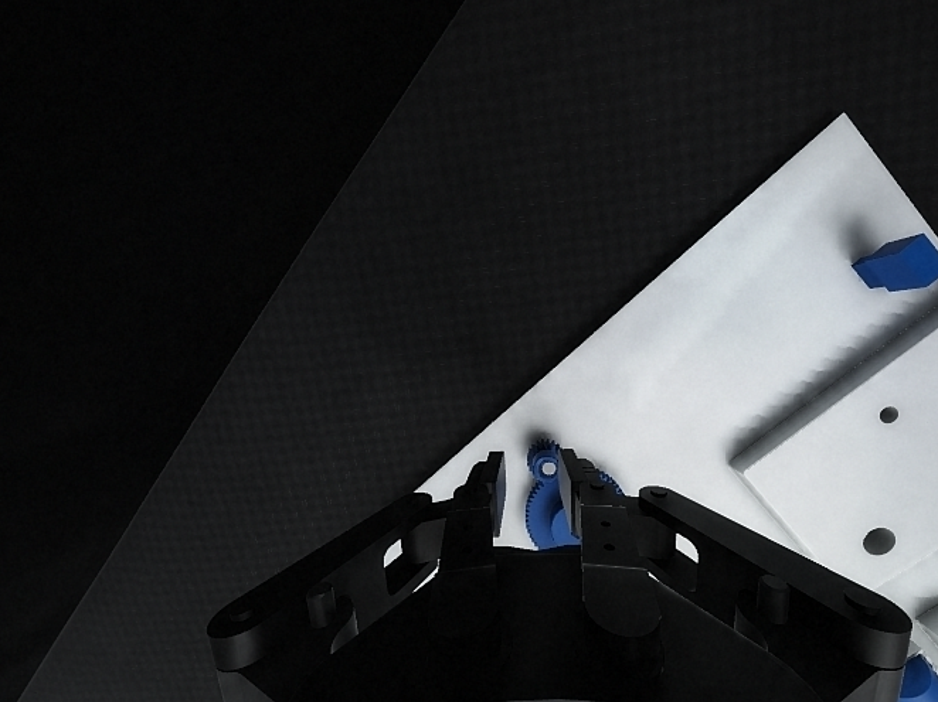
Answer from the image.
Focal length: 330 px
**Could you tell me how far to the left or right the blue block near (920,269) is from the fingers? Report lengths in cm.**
Right 17.6 cm

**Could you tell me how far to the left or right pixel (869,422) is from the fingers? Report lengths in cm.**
Right 17.8 cm

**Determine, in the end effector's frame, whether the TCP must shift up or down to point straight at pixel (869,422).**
Up

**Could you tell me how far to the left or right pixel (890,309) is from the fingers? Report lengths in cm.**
Right 19.3 cm

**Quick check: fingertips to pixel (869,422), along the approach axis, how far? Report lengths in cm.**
3.1 cm

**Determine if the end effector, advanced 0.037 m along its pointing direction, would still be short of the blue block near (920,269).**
No

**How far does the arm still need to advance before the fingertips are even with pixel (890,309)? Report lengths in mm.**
45 mm

